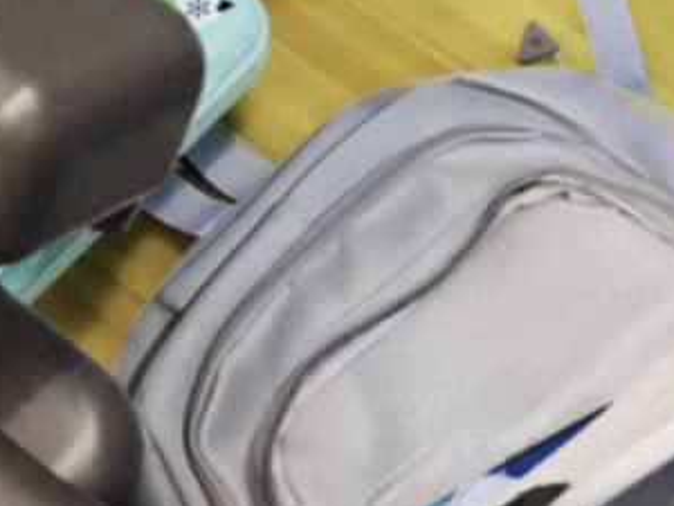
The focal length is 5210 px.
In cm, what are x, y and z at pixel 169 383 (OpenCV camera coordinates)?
(-7.7, 6.0, 239.0)

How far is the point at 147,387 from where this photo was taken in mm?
2393

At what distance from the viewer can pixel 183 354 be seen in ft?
7.856

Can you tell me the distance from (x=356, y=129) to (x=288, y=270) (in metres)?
0.080

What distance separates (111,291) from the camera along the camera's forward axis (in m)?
2.462

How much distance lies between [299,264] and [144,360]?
0.084 meters

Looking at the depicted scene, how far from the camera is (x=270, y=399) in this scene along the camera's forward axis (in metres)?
2.376

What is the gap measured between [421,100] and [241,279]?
123 mm

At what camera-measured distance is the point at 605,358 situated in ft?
7.805

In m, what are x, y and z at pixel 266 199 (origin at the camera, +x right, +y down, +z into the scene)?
(-0.033, -0.025, 2.426)

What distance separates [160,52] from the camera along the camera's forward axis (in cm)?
170.0

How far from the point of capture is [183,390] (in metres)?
2.386

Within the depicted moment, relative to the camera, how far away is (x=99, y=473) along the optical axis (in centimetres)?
178.1

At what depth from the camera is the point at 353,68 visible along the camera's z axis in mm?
2500

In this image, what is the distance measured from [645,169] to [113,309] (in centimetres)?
26.1

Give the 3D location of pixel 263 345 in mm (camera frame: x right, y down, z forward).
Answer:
(-33, 42, 2389)

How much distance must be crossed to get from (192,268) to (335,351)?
8.0 cm
